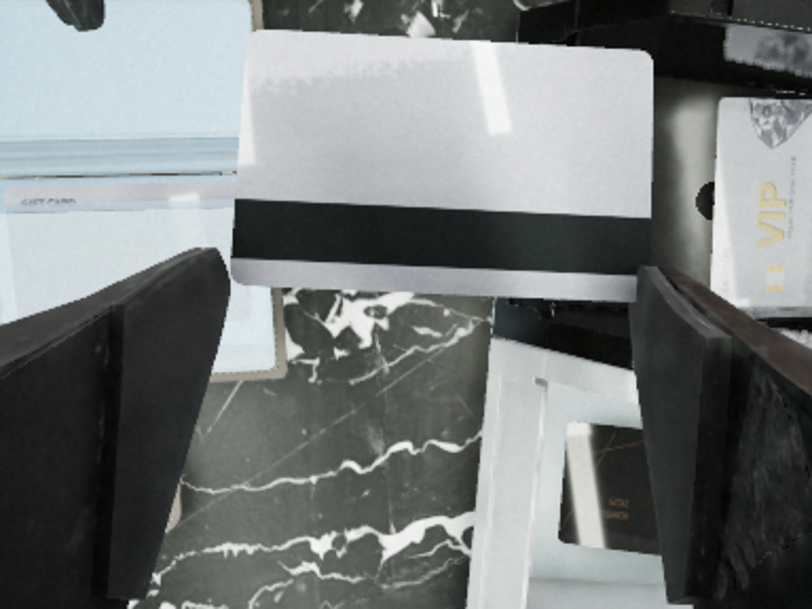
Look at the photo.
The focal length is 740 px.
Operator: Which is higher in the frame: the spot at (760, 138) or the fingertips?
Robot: The spot at (760, 138)
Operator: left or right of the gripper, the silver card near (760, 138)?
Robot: Right
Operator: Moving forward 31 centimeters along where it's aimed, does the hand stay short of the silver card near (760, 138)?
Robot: No
